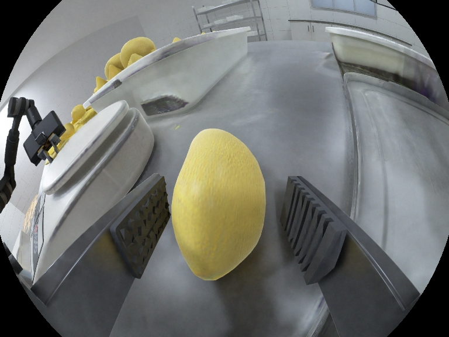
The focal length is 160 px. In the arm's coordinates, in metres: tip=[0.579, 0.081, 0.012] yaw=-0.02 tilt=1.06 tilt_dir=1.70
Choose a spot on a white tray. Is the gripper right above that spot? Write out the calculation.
White tray: pixel (153, 76)
Where the gripper would land: (236, 219)
Gap right in the image: about -0.075 m
Gap up in the image: about 0.133 m
Image right, in the arm's axes = (cos(yaw), sin(yaw)) = (cos(-0.02), sin(-0.02)) = (1.000, -0.020)
Image up, in the arm's axes = (-sin(yaw), cos(yaw)) = (0.020, 1.000)
Move = gap right * image right + gap up * image up = -0.075 * (1.000, -0.020) + 0.133 * (0.020, 1.000) = (-0.072, 0.135) m
New position = tip + move = (0.579, 0.081) + (-0.072, 0.135) = (0.507, 0.216) m
Length of the move = sqrt((-0.072)^2 + 0.135^2) = 0.153 m
Lined up (within 0.02 m)? 0.153 >= 0.02, so no
